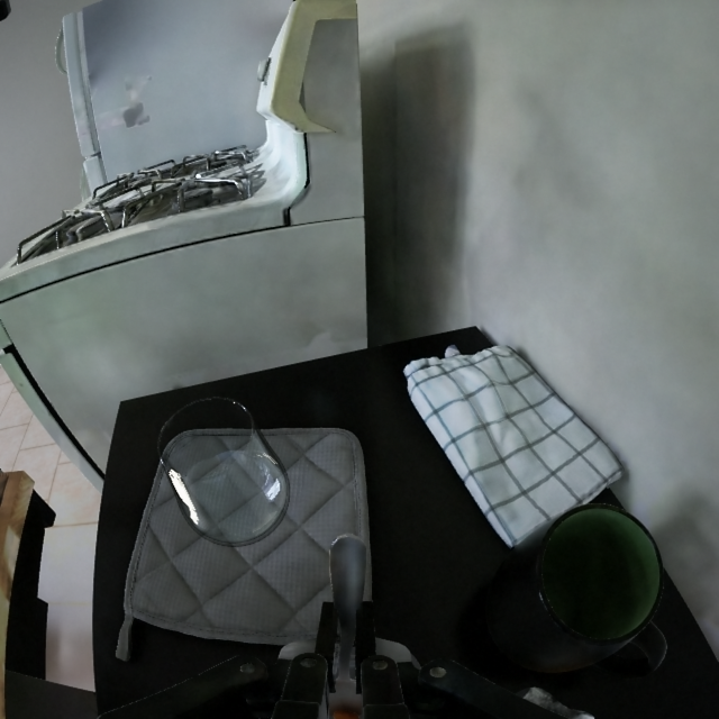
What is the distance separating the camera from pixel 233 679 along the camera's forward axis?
78 millimetres

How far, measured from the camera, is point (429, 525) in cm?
29.0

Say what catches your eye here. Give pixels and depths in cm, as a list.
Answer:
- checked white towel [520, 445]: 32.8 cm
- clear stemless glass [237, 512]: 21.9 cm
- mug [583, 607]: 20.4 cm

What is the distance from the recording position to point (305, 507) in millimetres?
295

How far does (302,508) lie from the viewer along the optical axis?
294 millimetres

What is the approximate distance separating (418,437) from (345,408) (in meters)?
0.086

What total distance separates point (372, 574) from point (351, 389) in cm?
21.3

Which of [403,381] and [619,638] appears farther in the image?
[403,381]

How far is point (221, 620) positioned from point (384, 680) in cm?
19.8

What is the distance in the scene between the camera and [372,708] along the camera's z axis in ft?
0.219

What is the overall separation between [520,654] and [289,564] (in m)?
0.180

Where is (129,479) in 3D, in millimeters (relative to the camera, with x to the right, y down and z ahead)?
(-240, 125, 322)

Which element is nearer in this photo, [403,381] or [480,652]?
[480,652]

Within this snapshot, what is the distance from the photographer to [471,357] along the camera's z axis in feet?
1.371

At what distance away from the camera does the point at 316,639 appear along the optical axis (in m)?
0.106

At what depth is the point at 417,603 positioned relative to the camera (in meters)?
0.237

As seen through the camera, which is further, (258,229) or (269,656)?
(258,229)

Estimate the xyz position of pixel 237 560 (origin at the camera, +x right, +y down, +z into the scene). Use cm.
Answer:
(-9.8, 16.1, 25.7)
